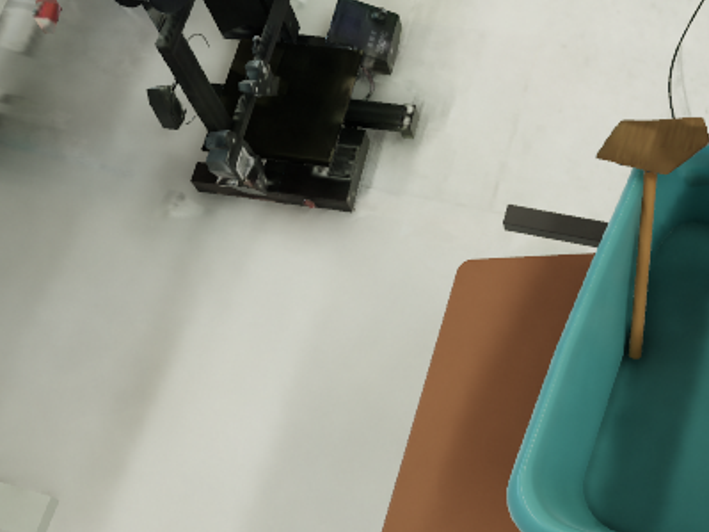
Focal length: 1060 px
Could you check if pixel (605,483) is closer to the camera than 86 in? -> Yes.
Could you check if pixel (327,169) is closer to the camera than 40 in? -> No.
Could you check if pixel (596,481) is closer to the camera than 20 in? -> No.
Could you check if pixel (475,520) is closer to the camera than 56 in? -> Yes.
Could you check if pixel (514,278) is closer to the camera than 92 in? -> Yes.
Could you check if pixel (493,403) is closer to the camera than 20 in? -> No.
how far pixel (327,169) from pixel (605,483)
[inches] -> 38.7
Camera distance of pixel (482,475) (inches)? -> 39.8
